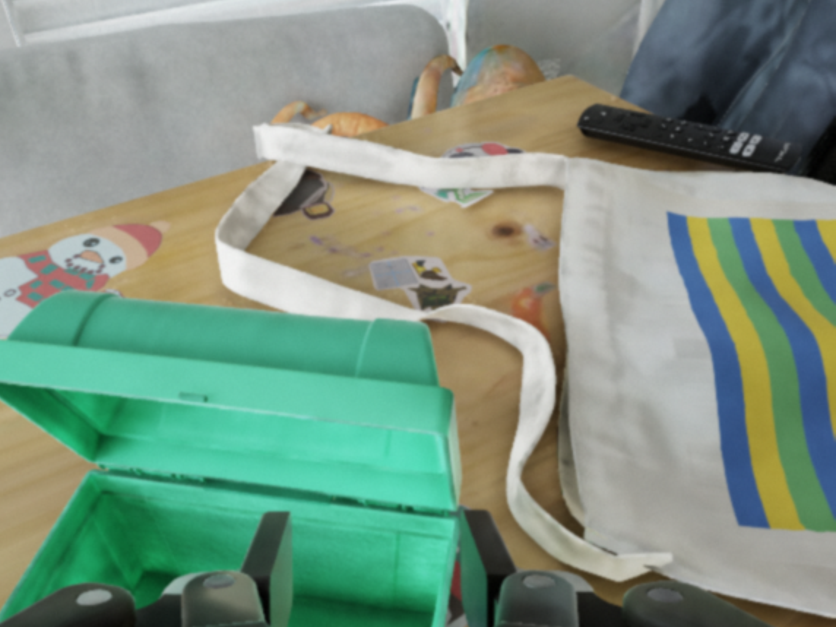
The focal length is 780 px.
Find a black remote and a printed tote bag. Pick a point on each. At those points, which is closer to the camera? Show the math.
Black remote: pixel (639, 132), depth ≈ 57.4 cm
Printed tote bag: pixel (738, 329), depth ≈ 40.4 cm
Comparison: 40.4 < 57.4
Answer: printed tote bag
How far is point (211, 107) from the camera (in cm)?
131.8
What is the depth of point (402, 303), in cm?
45.9
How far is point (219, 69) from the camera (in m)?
1.30
